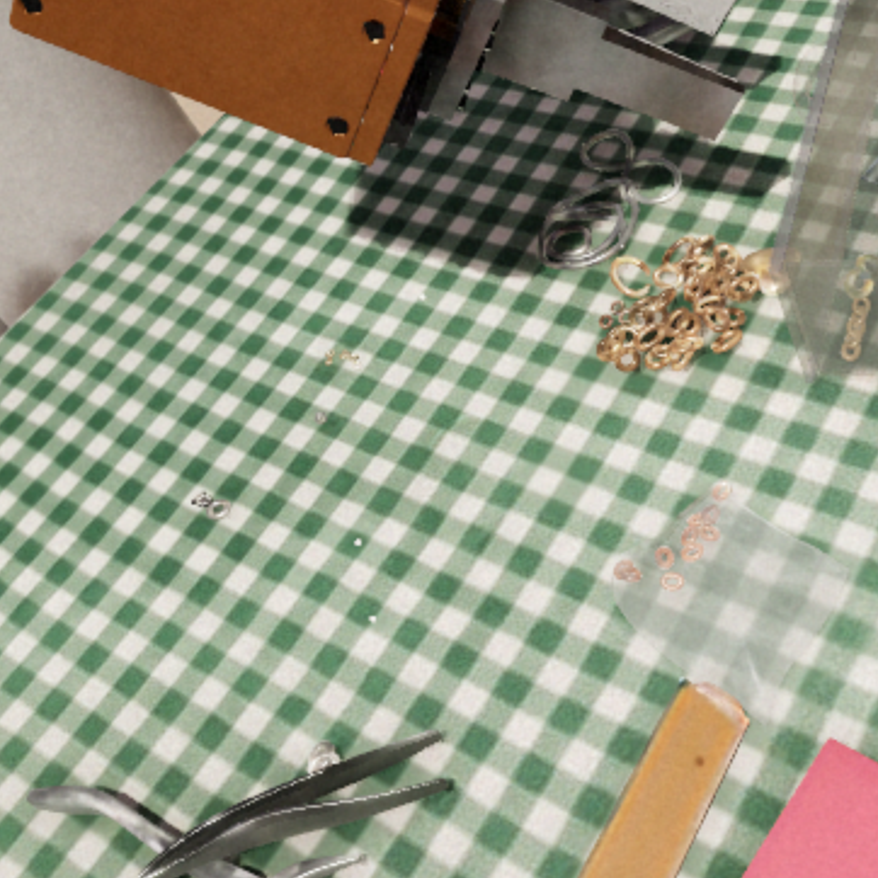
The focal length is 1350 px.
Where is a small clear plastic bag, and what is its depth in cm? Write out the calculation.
Position in the image: (765, 585)
Edges: (674, 664), (774, 526)
Span in pixels = sqrt((774 - 674)**2 + (664 - 526)**2) = 170 px
True span ~ 4.0 cm
Distance from the camera = focal length * true span / span in pixels = 1350 * 4.0 / 170 = 31.8 cm
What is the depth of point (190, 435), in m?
0.409
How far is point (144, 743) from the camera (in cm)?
33.8
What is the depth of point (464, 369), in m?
0.391
